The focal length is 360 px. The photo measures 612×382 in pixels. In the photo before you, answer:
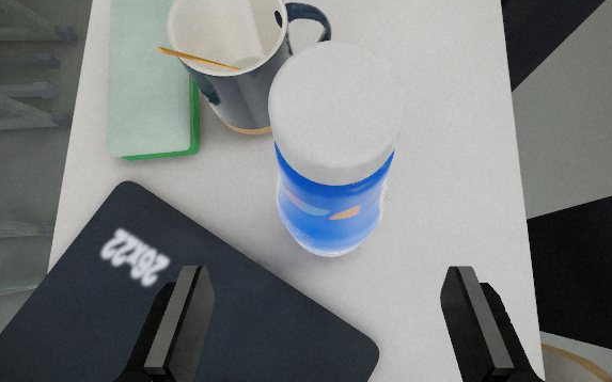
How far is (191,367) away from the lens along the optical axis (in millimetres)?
115

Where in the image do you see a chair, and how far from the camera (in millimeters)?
(30, 17), 1174 millimeters

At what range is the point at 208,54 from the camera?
0.302 meters

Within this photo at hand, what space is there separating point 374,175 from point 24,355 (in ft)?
1.062

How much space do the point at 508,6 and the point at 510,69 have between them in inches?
7.53

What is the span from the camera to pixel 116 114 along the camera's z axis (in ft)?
0.989

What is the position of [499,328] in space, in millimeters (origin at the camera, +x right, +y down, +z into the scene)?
(59, 42, 107)

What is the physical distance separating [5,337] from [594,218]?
1.744 ft

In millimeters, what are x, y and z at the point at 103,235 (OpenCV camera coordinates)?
(-169, 37, 312)

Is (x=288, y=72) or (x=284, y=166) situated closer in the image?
(x=288, y=72)

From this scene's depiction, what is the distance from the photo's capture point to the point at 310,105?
102 millimetres

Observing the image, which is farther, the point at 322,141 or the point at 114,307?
the point at 114,307

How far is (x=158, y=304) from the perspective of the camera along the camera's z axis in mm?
119

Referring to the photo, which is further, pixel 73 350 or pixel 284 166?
pixel 73 350

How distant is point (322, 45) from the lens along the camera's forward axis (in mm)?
106

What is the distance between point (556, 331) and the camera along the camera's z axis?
0.403 metres

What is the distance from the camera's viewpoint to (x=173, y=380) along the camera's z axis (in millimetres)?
103

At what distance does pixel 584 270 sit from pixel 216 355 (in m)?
0.366
